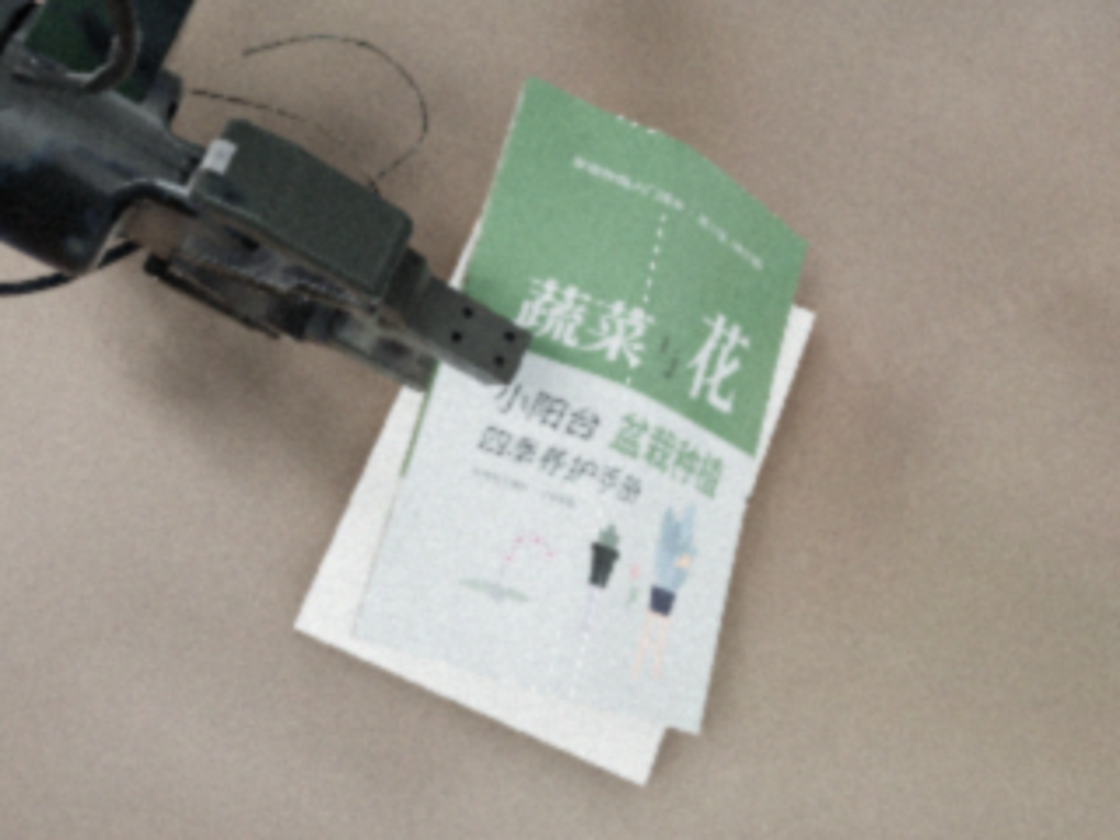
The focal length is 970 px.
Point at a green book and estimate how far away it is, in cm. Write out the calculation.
Position in the image: (596, 218)
Edge pixels: (523, 685), (682, 144)
Size in pixels = sqrt((682 - 523)^2 + (685 - 144)^2) = 564 px
Actual size: about 23.6 cm
Depth = focal length * actual size / size in pixels = 970 * 23.6 / 564 = 40.6 cm
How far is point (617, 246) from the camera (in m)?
0.41
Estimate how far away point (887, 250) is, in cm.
51.6
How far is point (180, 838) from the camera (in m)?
0.46
